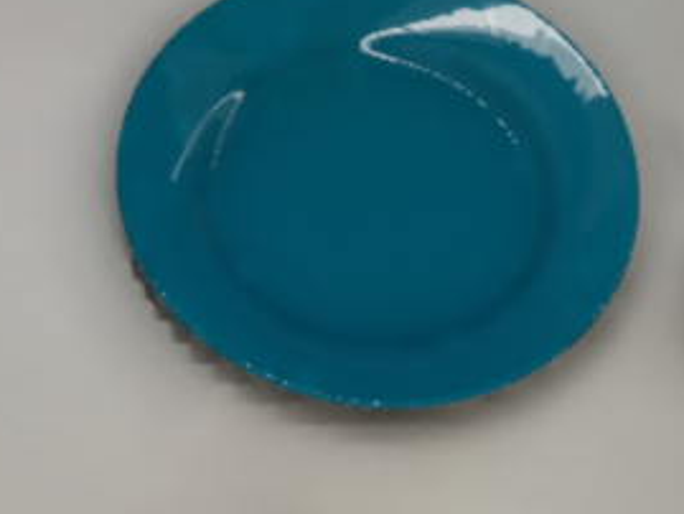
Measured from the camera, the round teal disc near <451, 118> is 987 millimeters away.
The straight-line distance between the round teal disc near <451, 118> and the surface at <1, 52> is 87 millimeters.
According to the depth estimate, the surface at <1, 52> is 988 millimeters from the camera.
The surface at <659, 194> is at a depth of 985 millimeters.
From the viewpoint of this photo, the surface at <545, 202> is 977 millimeters away.
